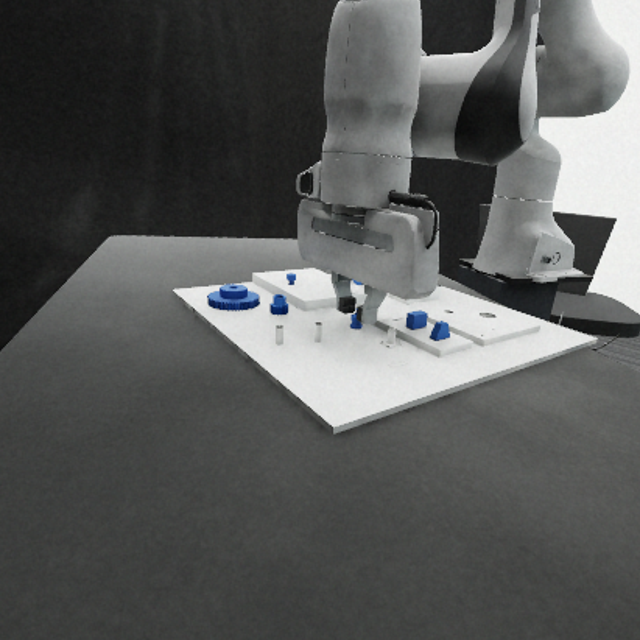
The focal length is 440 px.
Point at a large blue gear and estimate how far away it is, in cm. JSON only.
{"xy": [239, 296], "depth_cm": 53.4}
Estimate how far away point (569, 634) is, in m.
0.188
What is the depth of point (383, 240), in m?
0.414
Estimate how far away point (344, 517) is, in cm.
24.0
